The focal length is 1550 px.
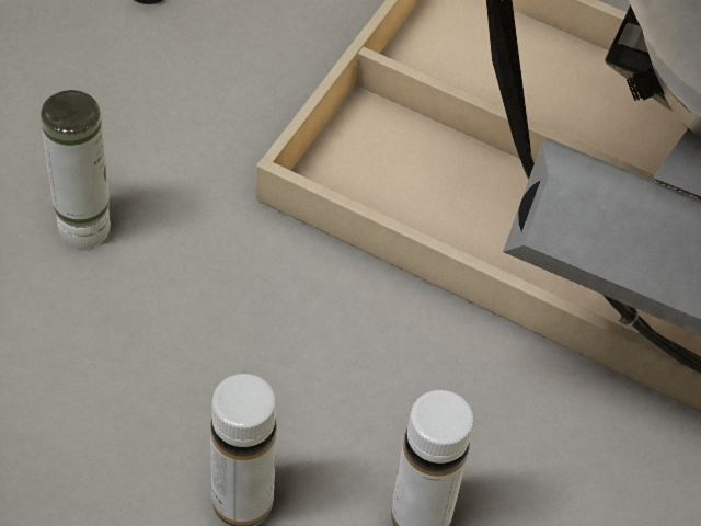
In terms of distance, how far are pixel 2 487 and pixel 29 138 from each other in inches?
7.07

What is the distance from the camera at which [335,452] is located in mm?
628

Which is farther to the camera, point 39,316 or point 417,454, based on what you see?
point 39,316

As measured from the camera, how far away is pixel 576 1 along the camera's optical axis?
2.472ft

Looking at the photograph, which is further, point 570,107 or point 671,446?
point 570,107

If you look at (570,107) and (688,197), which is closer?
(688,197)

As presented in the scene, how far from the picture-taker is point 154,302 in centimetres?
66.5

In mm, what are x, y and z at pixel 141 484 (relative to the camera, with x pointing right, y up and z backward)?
(-83, -88, -614)

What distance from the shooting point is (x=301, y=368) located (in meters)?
0.650

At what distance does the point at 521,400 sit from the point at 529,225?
0.412ft

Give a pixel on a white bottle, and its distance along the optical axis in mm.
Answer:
(239,488), 576 mm

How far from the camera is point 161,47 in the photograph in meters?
0.753

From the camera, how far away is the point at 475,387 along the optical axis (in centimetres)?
65.0

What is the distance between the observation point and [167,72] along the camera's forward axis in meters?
0.744

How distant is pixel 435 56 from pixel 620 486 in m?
0.240

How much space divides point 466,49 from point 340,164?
3.86 inches

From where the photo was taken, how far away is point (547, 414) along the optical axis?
2.115 ft

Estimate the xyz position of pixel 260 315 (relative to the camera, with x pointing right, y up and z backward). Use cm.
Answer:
(-3.9, -2.2, -66.5)
